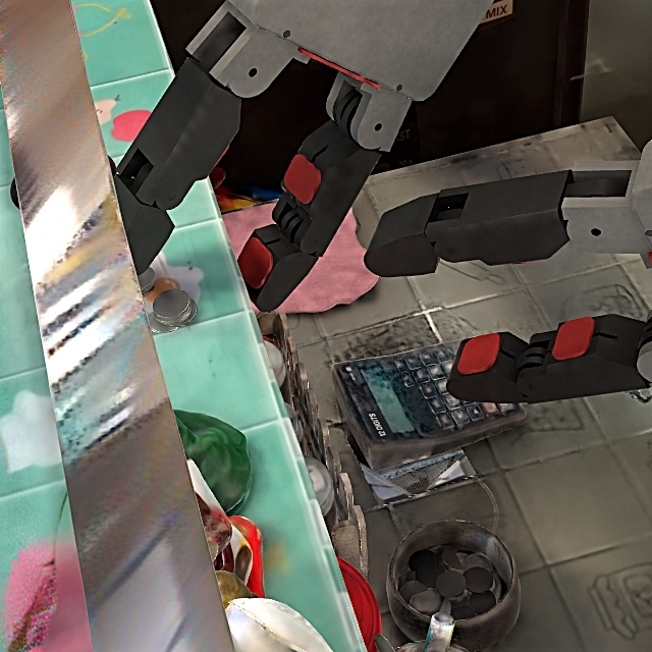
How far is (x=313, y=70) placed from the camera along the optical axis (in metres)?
1.554

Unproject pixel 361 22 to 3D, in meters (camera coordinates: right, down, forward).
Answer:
(0.022, -0.193, 0.826)

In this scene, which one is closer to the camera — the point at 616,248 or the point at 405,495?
the point at 616,248

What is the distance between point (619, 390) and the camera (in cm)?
85.7

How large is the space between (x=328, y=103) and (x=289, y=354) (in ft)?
0.790

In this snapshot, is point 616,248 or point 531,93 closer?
point 616,248

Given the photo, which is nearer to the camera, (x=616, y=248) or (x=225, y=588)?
(x=225, y=588)

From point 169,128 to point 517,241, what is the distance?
0.229 meters

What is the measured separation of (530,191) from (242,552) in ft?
0.919

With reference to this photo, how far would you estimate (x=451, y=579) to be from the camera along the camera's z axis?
98.2 cm

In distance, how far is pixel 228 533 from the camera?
642mm

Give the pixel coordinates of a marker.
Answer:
(437,643)

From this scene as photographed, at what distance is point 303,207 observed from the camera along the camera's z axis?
91.2 cm

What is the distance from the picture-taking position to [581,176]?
77.4 centimetres

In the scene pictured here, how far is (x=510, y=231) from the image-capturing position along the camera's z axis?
0.781 meters

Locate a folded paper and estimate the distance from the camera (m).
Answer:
[450, 471], 1.081 m

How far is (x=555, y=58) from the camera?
1645mm

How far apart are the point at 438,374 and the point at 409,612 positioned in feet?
0.820

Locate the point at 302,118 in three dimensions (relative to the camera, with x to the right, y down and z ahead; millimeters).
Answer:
(-30, -256, 1600)
